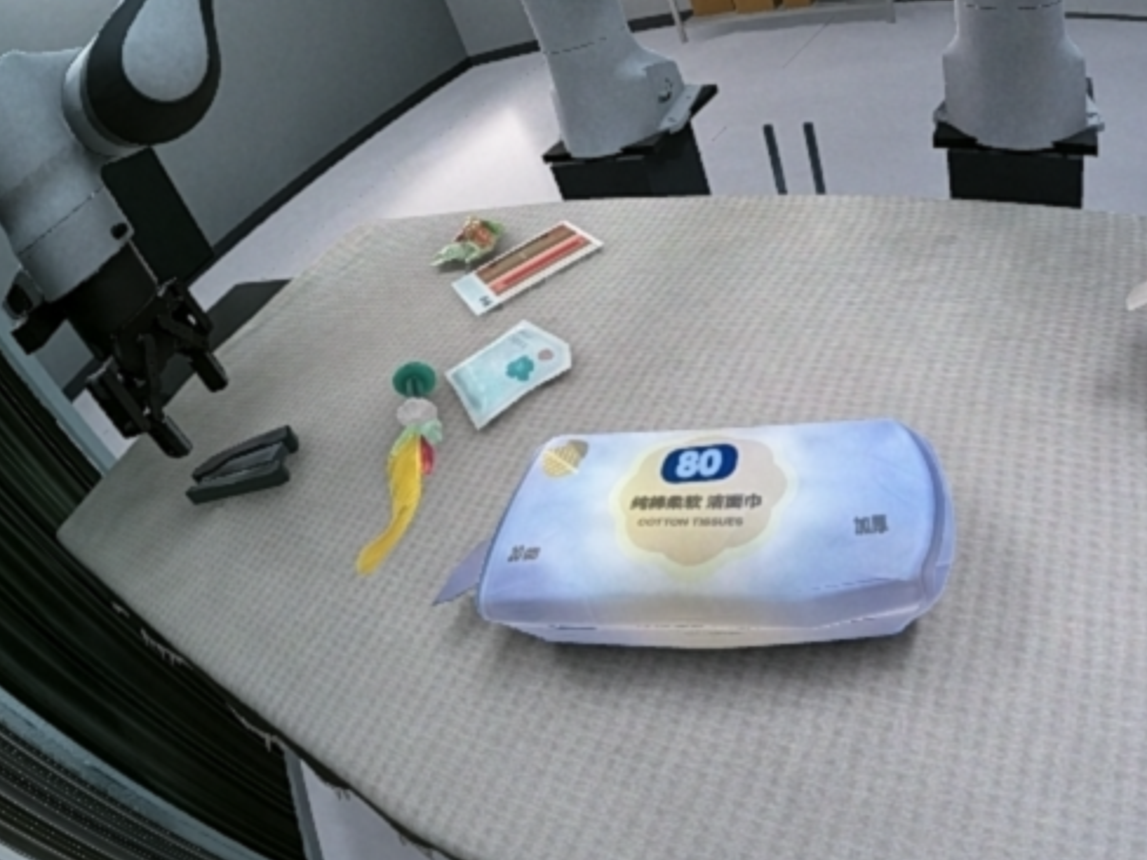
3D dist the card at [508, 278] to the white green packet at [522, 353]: 6 inches.
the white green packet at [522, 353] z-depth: 23 inches.
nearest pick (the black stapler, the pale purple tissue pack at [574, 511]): The pale purple tissue pack.
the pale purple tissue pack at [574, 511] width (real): 4 inches.
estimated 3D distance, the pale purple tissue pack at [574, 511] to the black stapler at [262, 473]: 14 inches.
